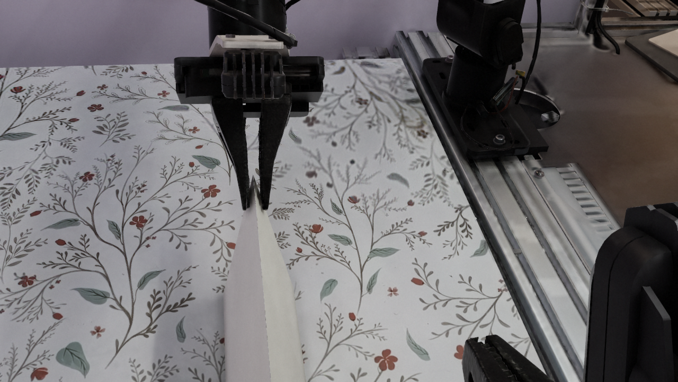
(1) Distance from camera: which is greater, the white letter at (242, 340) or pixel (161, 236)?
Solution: pixel (161, 236)
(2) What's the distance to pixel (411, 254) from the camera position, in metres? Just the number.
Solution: 0.568
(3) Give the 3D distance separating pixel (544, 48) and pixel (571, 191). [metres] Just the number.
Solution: 0.321
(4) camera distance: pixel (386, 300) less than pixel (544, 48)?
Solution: yes
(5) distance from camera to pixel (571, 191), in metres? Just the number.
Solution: 0.644
